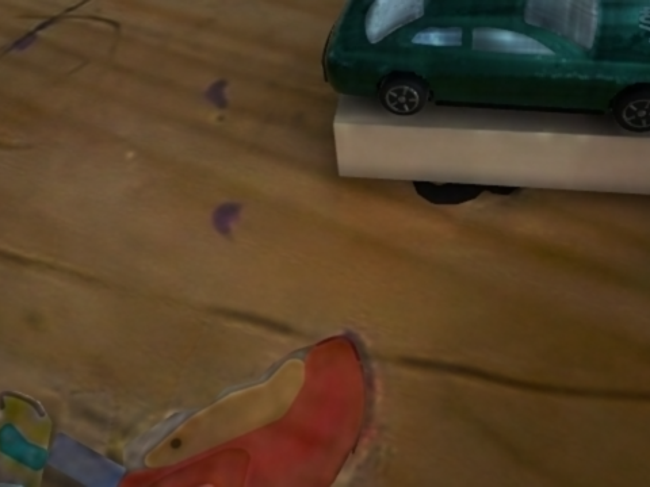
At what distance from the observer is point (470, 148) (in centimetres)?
16.4

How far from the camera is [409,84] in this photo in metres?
0.16

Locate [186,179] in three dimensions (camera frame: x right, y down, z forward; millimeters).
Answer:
(-29, -14, 181)

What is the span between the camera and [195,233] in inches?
6.73

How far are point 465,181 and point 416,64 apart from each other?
27 mm

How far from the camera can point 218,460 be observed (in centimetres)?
13.9

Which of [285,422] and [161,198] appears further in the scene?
[161,198]

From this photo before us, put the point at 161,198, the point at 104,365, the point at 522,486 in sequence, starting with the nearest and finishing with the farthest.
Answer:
1. the point at 522,486
2. the point at 104,365
3. the point at 161,198

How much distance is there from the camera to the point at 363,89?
164 mm

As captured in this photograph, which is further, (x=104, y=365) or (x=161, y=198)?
(x=161, y=198)

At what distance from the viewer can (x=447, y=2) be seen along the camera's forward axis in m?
0.15

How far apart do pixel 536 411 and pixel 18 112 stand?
13.5 cm

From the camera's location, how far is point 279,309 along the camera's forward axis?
0.16 metres

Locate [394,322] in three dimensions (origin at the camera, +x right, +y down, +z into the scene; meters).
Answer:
(0.012, 0.014, 0.153)

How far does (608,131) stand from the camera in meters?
0.16

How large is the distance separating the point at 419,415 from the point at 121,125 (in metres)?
0.10

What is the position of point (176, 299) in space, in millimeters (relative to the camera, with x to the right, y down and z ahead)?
(-28, 11, 161)

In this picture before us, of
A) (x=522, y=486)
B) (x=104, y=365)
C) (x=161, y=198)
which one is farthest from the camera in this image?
(x=161, y=198)

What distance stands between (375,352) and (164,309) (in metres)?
0.04

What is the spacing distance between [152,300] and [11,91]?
0.08 m

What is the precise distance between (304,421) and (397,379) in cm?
1.7

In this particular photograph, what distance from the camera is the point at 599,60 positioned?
0.15 meters

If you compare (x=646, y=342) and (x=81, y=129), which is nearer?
(x=646, y=342)
